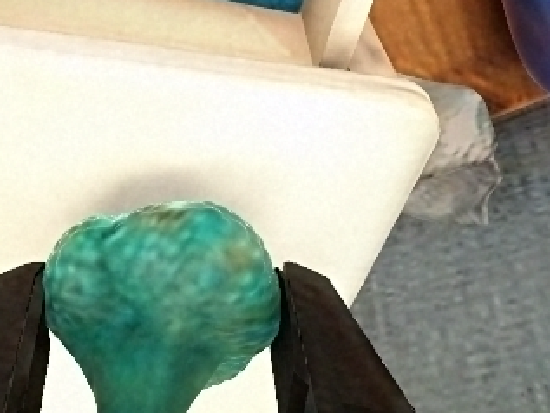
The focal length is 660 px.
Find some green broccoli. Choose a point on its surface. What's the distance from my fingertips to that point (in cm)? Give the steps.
Where the fingertips would meet: at (162, 305), depth ≈ 14.5 cm
Green broccoli: at (198, 285), depth ≈ 12.1 cm
Forward = object depth − fingertip depth = 12.1 − 14.5 = -2.4 cm
Right of the fingertips ≈ 0.7 cm
Down from the fingertips ≈ -1.0 cm
Total distance = √(forward² + right² + down²) = √((-2.4)² + 0.7² + (-1.0)²) = 2.7 cm
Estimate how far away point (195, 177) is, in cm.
14.3
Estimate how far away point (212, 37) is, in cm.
15.3
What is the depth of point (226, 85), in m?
0.129
